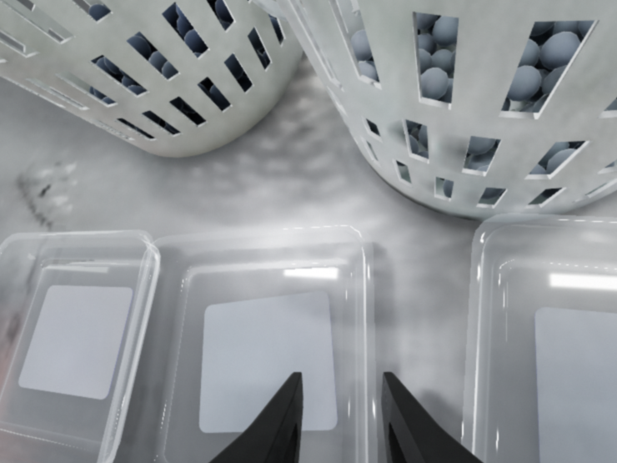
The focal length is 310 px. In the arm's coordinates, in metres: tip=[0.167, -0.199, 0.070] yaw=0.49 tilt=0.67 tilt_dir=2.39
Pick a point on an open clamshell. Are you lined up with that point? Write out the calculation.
Open clamshell: pixel (28, 445)
Spot straight below the gripper: (356, 376)
Error right in the picture ≈ -0.171 m
Error up in the picture ≈ -0.038 m
Picture right, in the arm's axes = (cos(yaw), sin(yaw)) = (cos(0.49), sin(0.49)) = (0.882, 0.471)
Picture up, in the arm's axes = (-sin(yaw), cos(yaw)) = (-0.471, 0.882)
Move = error right · picture right + error up · picture up = -0.171 · (0.882, 0.471) + (-0.038) · (-0.471, 0.882) = (-0.133, -0.114) m
Target = tip + move = (0.167, -0.199) + (-0.133, -0.114) = (0.034, -0.313) m
Length of the move = √((-0.133)² + (-0.114)²) = 0.175 m
Lined up (within 0.02 m)? 0.175 ≥ 0.02, so no
